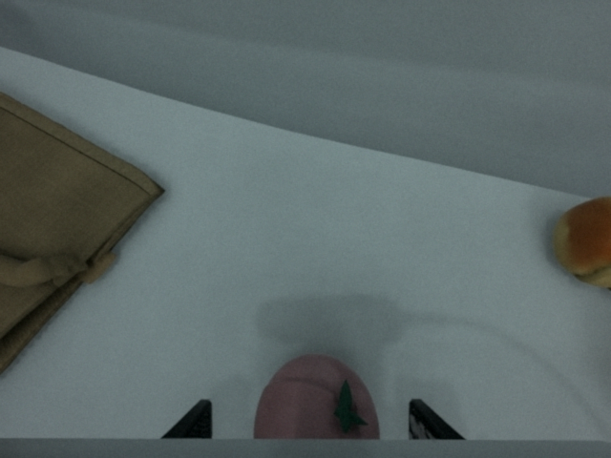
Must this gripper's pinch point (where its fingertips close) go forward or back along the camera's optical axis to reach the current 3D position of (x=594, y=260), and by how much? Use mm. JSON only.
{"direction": "forward", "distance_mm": 33}

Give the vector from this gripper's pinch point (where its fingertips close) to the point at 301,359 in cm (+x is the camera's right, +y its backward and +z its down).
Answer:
(-0.5, -0.9, -2.3)

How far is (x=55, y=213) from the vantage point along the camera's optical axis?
0.173m

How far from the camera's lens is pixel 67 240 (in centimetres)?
16.4

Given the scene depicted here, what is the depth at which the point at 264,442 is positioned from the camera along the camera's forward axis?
0.057ft

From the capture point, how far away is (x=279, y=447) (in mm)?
16

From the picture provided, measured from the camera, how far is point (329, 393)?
0.329 ft

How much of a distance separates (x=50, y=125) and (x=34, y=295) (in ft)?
0.514

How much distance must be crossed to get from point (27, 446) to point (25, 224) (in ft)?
0.805

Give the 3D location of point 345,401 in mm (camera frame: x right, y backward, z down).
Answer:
(17, -98, 76)

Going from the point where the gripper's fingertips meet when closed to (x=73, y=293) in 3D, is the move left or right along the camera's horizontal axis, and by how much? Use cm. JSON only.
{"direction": "left", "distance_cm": 17.1}

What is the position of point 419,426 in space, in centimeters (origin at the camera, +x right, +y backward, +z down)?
(5.0, -9.9, 8.7)

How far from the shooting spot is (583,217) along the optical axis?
6.03 inches

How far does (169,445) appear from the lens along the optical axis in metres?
0.017

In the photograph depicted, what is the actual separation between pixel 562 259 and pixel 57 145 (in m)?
0.416

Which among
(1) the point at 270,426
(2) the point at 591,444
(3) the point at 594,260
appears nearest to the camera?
(2) the point at 591,444

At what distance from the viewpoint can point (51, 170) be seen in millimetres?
187

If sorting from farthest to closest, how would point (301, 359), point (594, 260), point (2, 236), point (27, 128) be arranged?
point (27, 128)
point (2, 236)
point (594, 260)
point (301, 359)

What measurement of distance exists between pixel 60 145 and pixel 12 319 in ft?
0.479

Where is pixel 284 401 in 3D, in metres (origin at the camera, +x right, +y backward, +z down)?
(-0.009, -0.100, 0.077)

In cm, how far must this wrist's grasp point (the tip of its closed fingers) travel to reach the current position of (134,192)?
20.2

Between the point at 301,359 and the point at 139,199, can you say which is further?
the point at 139,199

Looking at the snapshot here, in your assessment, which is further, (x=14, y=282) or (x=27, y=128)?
(x=27, y=128)

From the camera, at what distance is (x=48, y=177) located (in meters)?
0.184

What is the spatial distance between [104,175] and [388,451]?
25.2 centimetres

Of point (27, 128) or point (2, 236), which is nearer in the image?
point (2, 236)

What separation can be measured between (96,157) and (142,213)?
0.068 meters
